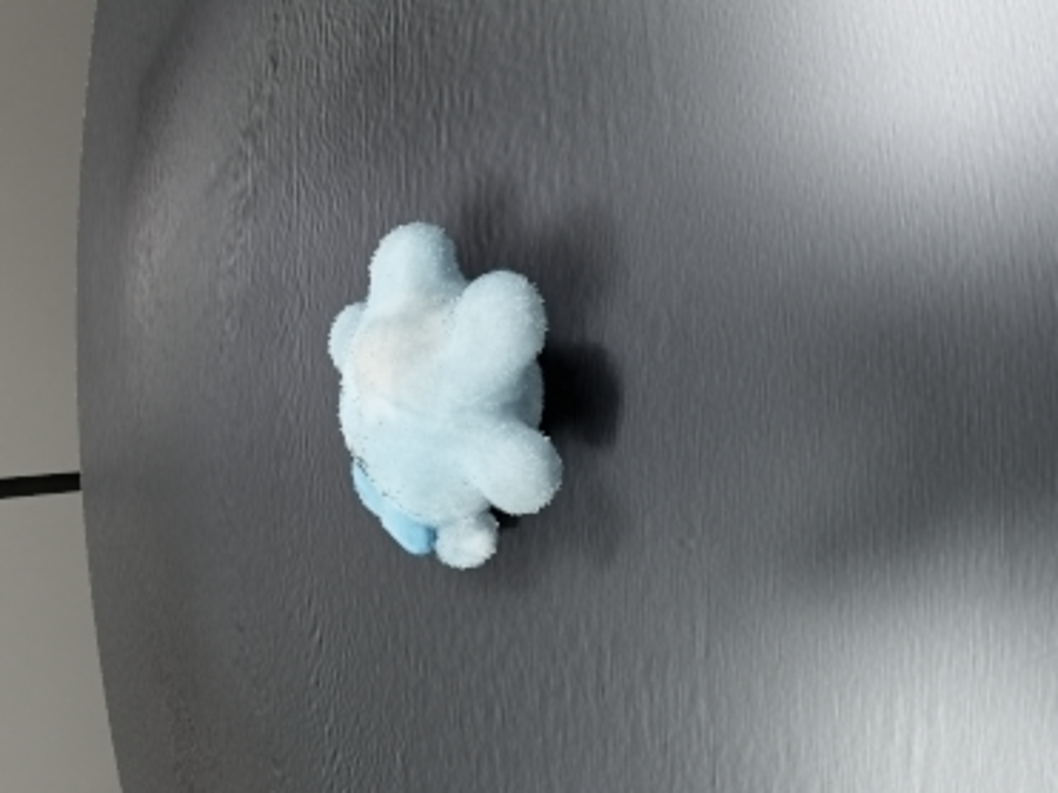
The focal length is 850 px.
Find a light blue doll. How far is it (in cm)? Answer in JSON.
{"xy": [452, 423], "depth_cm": 20.9}
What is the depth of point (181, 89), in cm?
39.9
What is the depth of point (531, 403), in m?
0.23
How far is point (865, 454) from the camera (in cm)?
18.7
